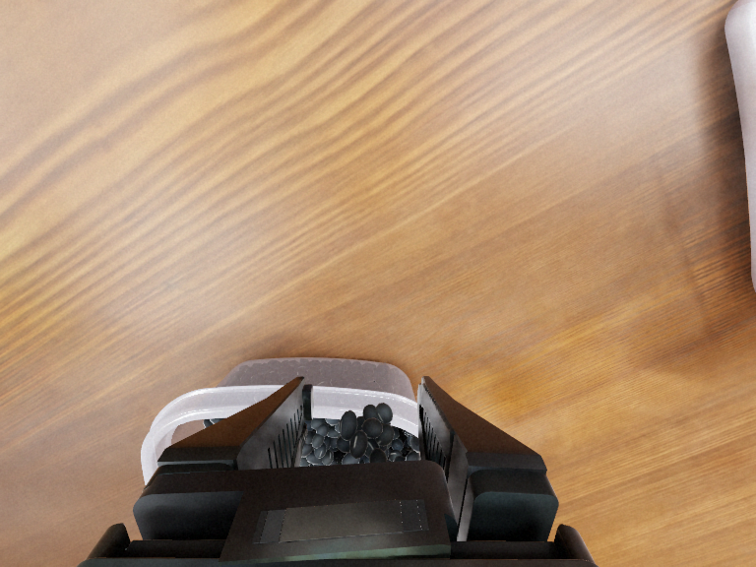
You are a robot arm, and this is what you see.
With respect to the gripper, is point x=615, y=130 located on the left or on the right? right
Tell me the sideways distance I'd have to cover to line up with point x=66, y=395. 22.4 cm to the left
wrist cam: point x=275, y=51 above or below the jaws' center line, how far 15.4 cm up
Please estimate how far point x=615, y=130 lies ahead of the gripper tips along its pointing axis. 7.5 cm
Looking at the gripper, is point x=275, y=51 off to its left or its right? left
Estimate the vertical offset, in the gripper's frame, from the end-effector axis to point x=66, y=395. 6.3 cm down
Measure how far point x=615, y=130 sits above or below the gripper's centerline in the wrist view. 11.6 cm up
